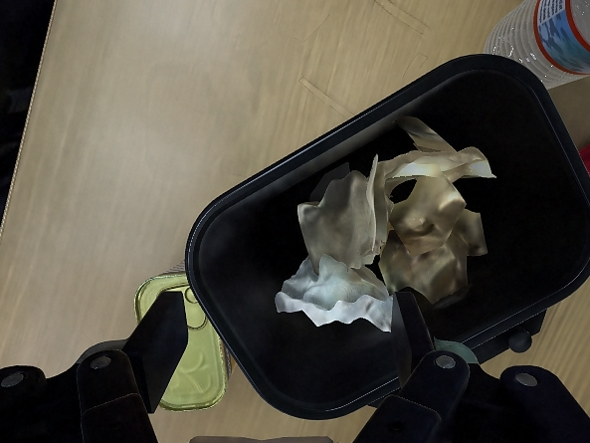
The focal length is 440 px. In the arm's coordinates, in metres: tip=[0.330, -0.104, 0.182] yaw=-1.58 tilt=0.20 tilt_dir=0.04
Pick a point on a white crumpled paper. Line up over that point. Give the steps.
White crumpled paper: pixel (355, 292)
Where the gripper would land: (312, 223)
Offset right in the image ~ 0.029 m
Offset up in the image ~ -0.022 m
Image right, in the arm's axes = (cos(yaw), sin(yaw)) = (cos(-1.58), sin(-1.58)) = (-0.009, -1.000)
Image up, in the arm's axes = (-sin(yaw), cos(yaw)) = (1.000, -0.009)
Move = offset right * image right + offset up * image up = 0.029 * (-0.009, -1.000) + (-0.022) * (1.000, -0.009) = (-0.022, -0.029) m
Goal = tip + move = (0.330, -0.104) + (-0.022, -0.029) = (0.308, -0.133) m
Distance to move = sqrt((-0.022)**2 + (-0.029)**2) = 0.036 m
Lined up before the move (within 0.02 m)? 0.036 >= 0.02, so no
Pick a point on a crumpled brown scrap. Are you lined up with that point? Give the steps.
Crumpled brown scrap: pixel (330, 213)
Where the gripper would land: (312, 223)
Offset right in the image ~ 0.015 m
Offset up in the image ~ 0.024 m
Image right, in the arm's axes = (cos(yaw), sin(yaw)) = (cos(-1.58), sin(-1.58)) = (-0.009, -1.000)
Image up, in the arm's axes = (-sin(yaw), cos(yaw)) = (1.000, -0.009)
Move = offset right * image right + offset up * image up = 0.015 * (-0.009, -1.000) + 0.024 * (1.000, -0.009) = (0.024, -0.015) m
Goal = tip + move = (0.330, -0.104) + (0.024, -0.015) = (0.354, -0.119) m
Distance to move = sqrt(0.024**2 + (-0.015)**2) = 0.028 m
Lined up (within 0.02 m)? 0.028 >= 0.02, so no
